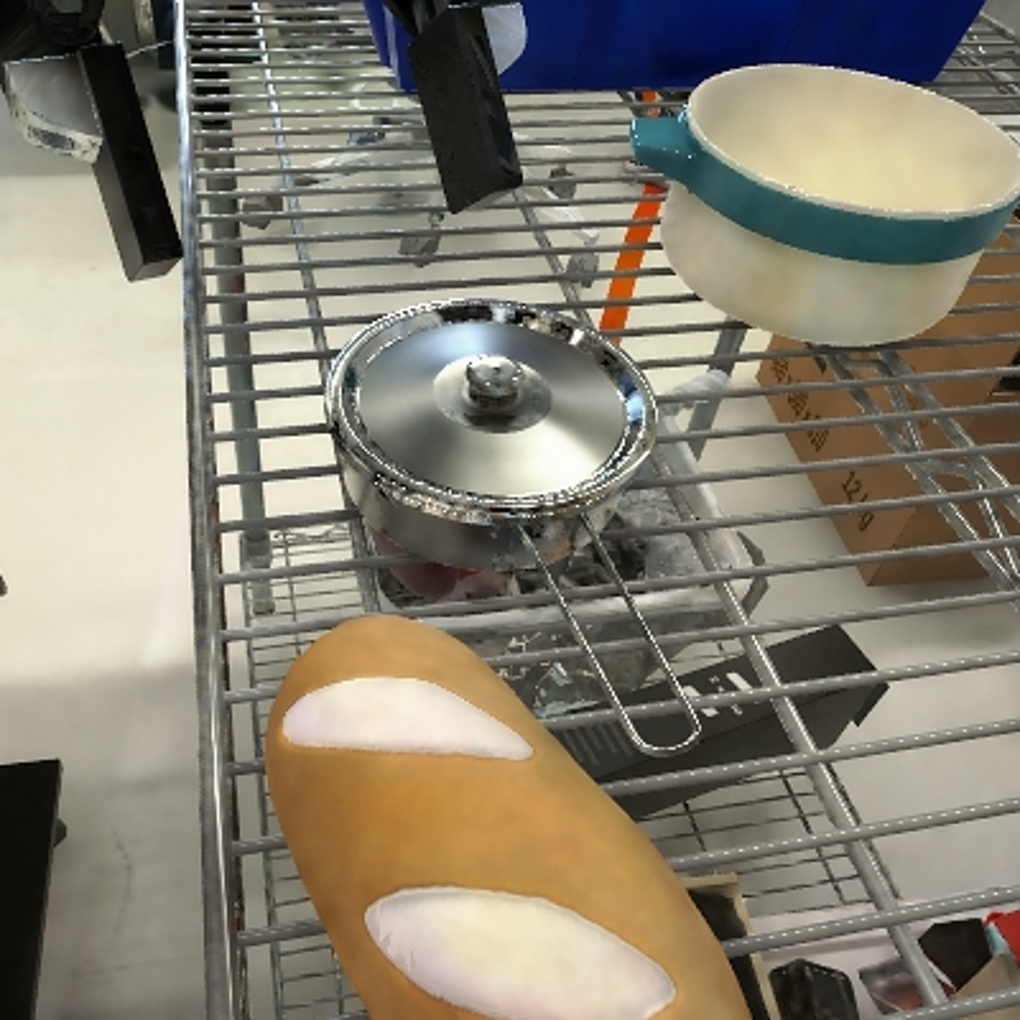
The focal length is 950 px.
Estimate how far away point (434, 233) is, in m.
0.407
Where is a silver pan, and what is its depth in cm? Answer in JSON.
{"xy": [490, 411], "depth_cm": 27.5}
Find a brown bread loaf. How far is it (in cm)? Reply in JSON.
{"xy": [401, 850], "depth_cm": 16.5}
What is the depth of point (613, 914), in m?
0.156
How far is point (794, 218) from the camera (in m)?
0.325
